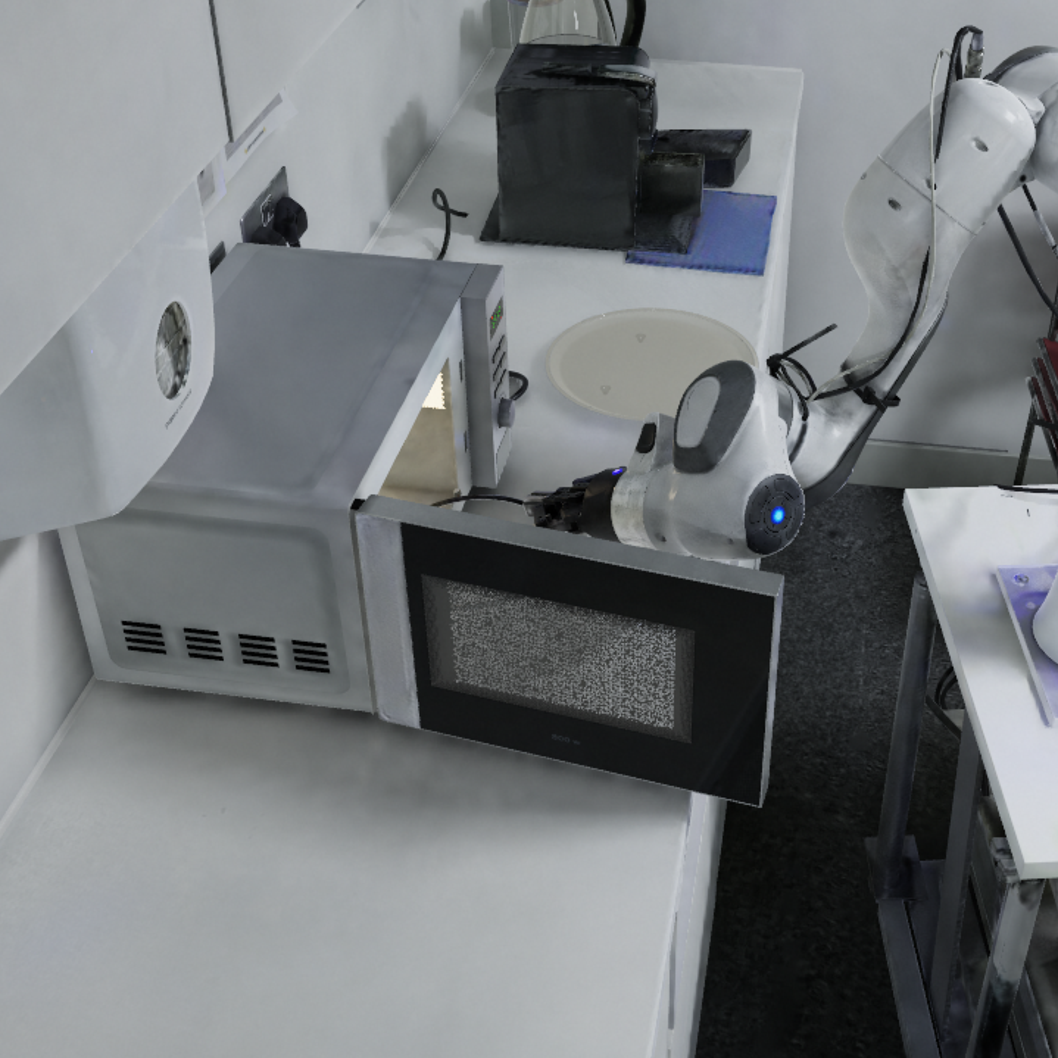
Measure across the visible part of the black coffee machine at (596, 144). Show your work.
Real size ≈ 29.4 cm
Opposite edges: (589, 248), (603, 42)
Size in pixels = sqrt((603 - 589)^2 + (248 - 42)^2) = 206 px
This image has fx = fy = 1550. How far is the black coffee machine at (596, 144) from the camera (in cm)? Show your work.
Distance = focal length * real size / size in pixels = 1550 * 29.4 / 206 = 221.2 cm
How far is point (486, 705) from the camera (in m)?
1.360
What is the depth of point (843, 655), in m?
2.832
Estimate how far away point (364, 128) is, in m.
2.134
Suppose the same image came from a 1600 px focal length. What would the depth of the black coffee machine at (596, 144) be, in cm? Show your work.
Distance = focal length * real size / size in pixels = 1600 * 29.4 / 206 = 228.3 cm
